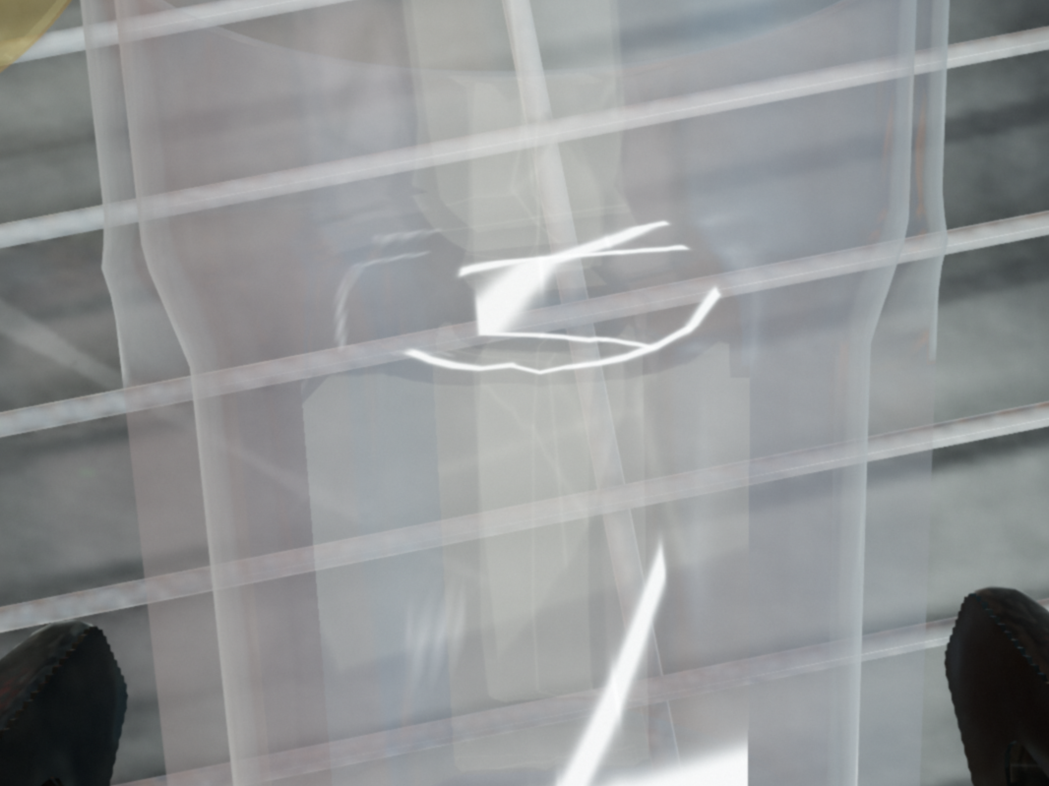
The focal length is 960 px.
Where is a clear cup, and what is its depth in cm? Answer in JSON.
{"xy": [446, 132], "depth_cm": 5.5}
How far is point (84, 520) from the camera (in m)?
0.153
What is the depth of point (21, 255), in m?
0.157
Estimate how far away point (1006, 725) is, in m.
0.088
